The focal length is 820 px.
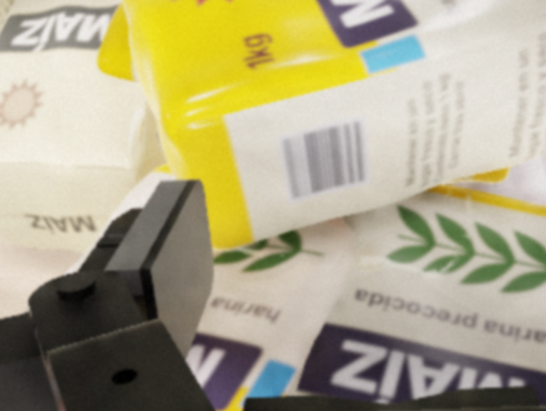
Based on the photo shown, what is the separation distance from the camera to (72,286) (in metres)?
0.11

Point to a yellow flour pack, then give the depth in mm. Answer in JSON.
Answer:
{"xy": [486, 5], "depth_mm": 257}

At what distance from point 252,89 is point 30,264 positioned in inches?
7.54

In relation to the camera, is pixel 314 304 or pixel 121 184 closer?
pixel 314 304

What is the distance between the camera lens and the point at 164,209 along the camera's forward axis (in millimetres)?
137

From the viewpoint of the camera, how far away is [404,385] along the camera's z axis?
243 mm

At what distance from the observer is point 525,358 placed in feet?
0.81

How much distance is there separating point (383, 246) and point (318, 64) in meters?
0.07

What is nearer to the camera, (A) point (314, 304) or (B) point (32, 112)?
(A) point (314, 304)

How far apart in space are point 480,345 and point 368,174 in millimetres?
65

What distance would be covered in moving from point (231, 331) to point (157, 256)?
144 mm

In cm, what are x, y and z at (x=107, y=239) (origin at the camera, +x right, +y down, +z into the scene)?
(-2.6, 0.5, 13.8)

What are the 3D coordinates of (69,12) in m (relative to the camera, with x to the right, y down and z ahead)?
(-0.091, -0.087, 0.384)

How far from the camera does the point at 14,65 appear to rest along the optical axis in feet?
1.22

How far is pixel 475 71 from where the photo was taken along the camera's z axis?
0.826 ft

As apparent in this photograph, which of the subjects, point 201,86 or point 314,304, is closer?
point 201,86

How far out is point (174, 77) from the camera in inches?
9.87

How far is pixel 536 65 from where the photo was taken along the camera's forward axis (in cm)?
25.8
